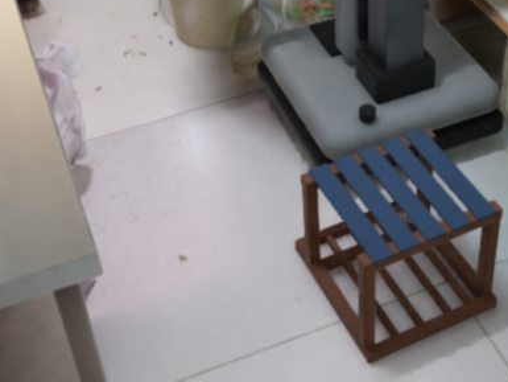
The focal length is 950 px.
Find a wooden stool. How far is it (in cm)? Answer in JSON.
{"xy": [399, 242], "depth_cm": 181.6}
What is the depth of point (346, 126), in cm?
221.5
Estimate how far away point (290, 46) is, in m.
2.47
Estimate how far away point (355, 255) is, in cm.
213.7
